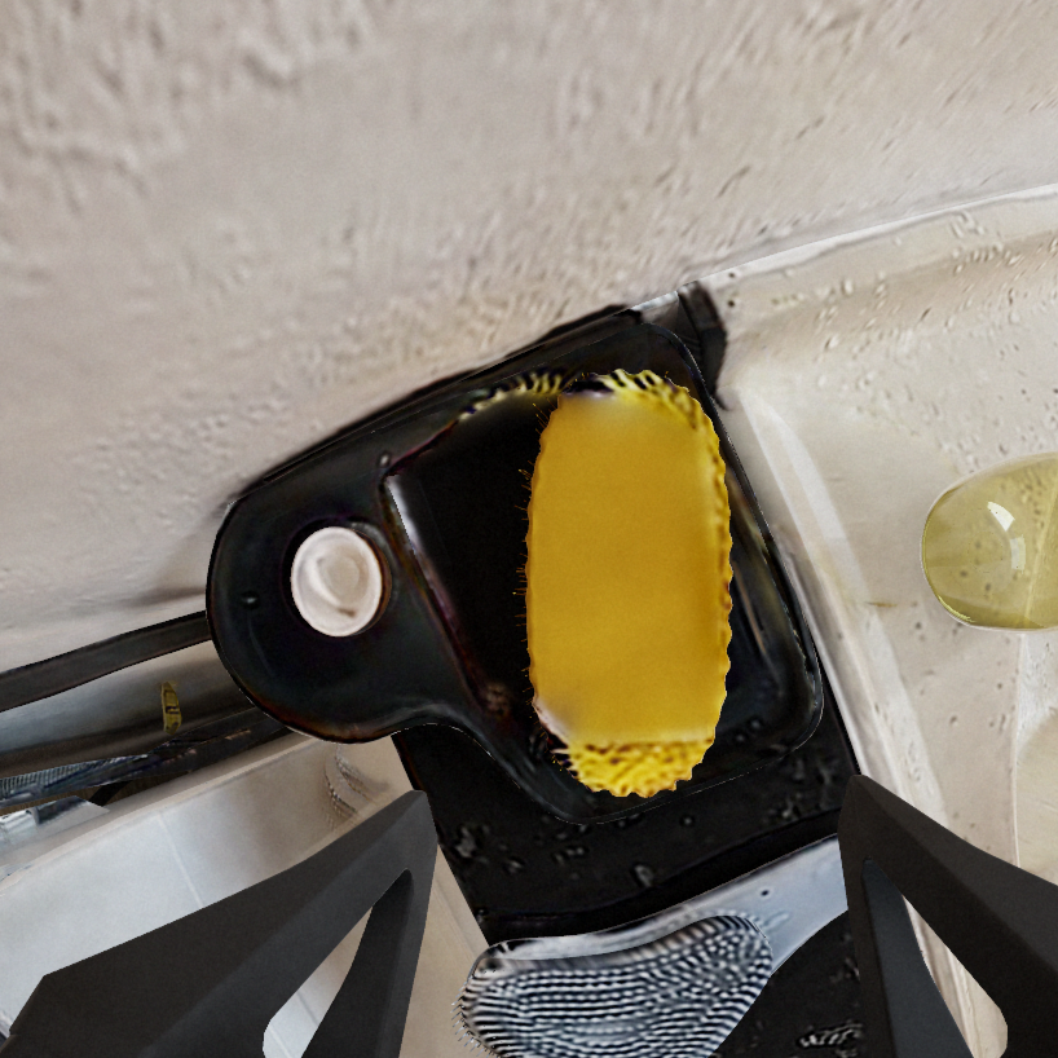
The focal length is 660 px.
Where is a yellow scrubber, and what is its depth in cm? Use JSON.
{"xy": [598, 642], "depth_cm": 18.0}
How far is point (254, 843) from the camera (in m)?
0.412
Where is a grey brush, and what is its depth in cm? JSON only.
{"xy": [696, 948], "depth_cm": 19.1}
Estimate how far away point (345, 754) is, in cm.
60.7
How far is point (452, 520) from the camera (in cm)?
22.9
